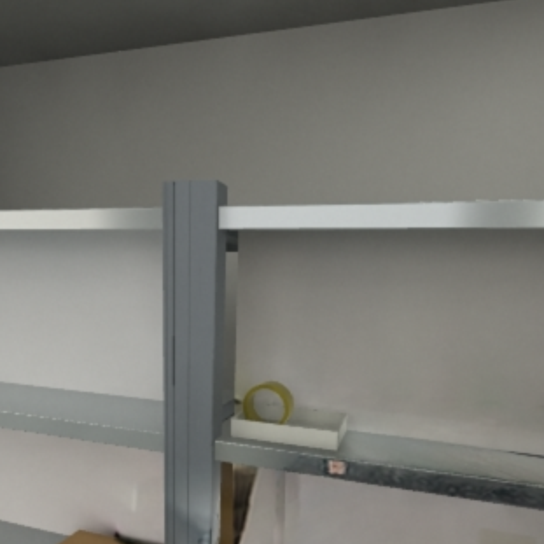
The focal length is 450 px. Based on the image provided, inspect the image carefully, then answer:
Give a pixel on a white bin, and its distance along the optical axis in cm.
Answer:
(322, 438), 74.5 cm

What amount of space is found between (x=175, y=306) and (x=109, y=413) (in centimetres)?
32.5

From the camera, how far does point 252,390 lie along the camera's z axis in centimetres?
83.5

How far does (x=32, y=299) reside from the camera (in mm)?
1144

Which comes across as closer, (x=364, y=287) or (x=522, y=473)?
(x=522, y=473)

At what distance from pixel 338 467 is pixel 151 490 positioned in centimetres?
53.3

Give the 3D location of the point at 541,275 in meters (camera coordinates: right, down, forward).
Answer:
(0.450, 0.028, 0.804)

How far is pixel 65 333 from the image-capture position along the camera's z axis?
1.12 metres

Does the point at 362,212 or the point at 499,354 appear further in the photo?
the point at 499,354

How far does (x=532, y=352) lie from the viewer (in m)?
0.79

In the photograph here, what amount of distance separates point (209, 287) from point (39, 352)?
2.121 feet

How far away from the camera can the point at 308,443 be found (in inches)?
29.55

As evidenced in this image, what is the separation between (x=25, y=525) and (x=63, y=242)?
30.82 inches

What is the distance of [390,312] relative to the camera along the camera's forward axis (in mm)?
866

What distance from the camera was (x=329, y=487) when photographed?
86.1cm

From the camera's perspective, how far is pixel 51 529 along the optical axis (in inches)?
42.44

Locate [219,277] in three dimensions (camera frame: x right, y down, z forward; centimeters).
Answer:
(-9.3, 2.9, 79.1)
